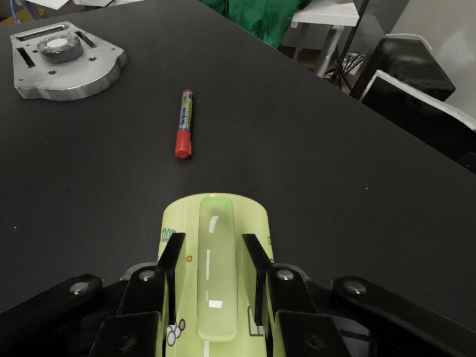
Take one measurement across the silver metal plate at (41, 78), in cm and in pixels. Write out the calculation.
True span ≈ 19.2 cm
Edge pixels: (13, 66), (125, 54)
Span in the image = √((125 - 13)² + (66 - 54)²) = 113 px
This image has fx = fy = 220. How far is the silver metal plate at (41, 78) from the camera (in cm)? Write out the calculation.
Distance from the camera = focal length · true span / span in the image = 220 · 19.2 / 113 = 37.4 cm
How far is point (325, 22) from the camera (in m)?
0.630
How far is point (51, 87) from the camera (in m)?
0.342
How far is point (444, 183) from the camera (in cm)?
25.4
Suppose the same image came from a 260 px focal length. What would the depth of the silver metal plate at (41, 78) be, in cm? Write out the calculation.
Distance from the camera = focal length · true span / span in the image = 260 · 19.2 / 113 = 44.2 cm
